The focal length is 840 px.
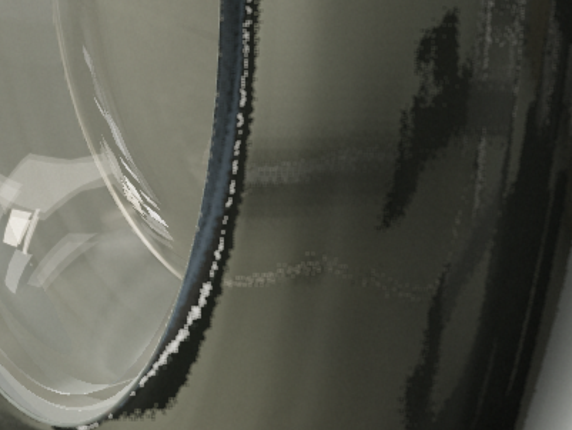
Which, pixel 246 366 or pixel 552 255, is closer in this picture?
pixel 552 255

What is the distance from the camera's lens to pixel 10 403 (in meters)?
0.30

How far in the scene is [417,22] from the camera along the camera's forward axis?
0.09 metres

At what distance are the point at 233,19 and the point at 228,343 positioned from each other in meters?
0.06

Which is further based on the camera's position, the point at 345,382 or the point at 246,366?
the point at 246,366

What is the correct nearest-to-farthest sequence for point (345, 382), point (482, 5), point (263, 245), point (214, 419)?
1. point (482, 5)
2. point (345, 382)
3. point (263, 245)
4. point (214, 419)

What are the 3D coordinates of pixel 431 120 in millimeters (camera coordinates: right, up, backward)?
(15, 10, -91)

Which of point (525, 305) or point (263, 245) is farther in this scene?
point (263, 245)

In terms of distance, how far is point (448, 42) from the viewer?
8.7 centimetres

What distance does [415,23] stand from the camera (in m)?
0.09

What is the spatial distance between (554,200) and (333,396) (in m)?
0.05

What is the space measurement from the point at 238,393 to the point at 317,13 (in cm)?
6.8

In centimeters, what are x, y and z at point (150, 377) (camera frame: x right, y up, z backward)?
(-3.2, -3.9, -20.1)

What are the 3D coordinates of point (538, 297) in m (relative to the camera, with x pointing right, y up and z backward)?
(0.025, -0.008, -0.085)

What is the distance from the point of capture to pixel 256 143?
0.442 ft

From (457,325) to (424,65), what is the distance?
0.092 feet

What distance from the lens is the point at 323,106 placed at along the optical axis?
0.363ft

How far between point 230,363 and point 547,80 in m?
0.09

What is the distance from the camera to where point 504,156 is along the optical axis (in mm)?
83

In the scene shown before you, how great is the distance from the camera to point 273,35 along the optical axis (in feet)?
0.41

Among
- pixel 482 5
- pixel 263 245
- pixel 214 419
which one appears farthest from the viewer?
pixel 214 419

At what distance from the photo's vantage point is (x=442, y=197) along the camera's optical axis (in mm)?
91
